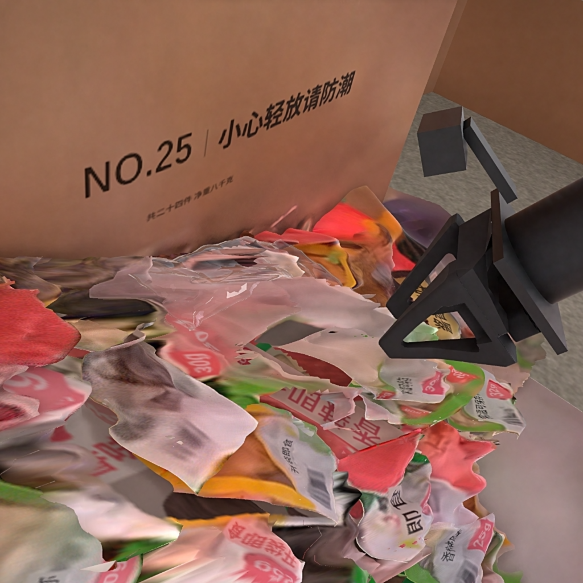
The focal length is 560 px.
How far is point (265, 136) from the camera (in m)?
0.501
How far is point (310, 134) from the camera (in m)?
0.563
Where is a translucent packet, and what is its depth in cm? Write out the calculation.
Pixel: (126, 382)
Edges: (105, 348), (222, 467)
Apparent span = √((222 - 105)² + (467 - 348)²) = 167 px
True span ≈ 9.2 cm
Depth = focal length × true span / apparent span = 560 × 9.2 / 167 = 30.9 cm
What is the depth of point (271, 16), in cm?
42.0
